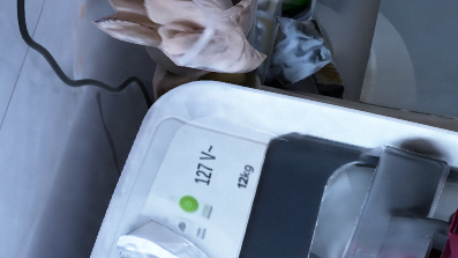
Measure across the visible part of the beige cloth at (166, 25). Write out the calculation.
Physical size ≈ 14.5 cm
Opposite edges: (94, 25), (237, 25)
Size in the image = 237 − 94 = 143 px
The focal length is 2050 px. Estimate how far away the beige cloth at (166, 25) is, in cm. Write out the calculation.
Depth = focal length × physical size ÷ size in the image = 2050 × 14.5 ÷ 143 = 207.9 cm
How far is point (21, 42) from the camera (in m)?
1.888
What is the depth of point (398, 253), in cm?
199.3
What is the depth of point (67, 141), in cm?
211.8
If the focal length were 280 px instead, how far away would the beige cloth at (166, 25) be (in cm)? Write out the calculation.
Depth = focal length × physical size ÷ size in the image = 280 × 14.5 ÷ 143 = 28.4 cm
